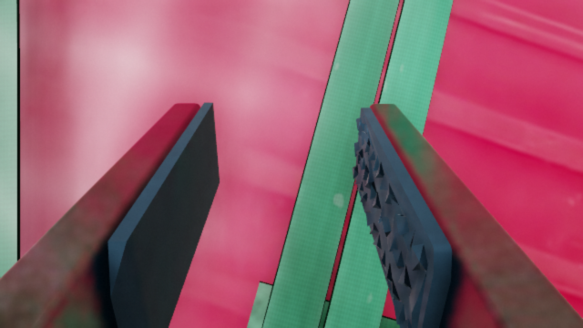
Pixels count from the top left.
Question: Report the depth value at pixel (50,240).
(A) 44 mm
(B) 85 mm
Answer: (A) 44 mm

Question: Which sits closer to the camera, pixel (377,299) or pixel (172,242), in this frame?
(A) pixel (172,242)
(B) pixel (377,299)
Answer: (A) pixel (172,242)

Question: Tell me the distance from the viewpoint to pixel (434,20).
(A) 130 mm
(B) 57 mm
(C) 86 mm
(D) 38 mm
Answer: (A) 130 mm

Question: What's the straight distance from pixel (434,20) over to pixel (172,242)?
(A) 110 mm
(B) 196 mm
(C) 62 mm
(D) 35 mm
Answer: (A) 110 mm

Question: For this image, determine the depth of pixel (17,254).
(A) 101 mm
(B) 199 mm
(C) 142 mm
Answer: (A) 101 mm

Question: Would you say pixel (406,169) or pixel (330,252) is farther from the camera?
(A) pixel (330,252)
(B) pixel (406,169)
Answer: (A) pixel (330,252)

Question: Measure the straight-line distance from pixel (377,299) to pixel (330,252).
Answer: 19 mm

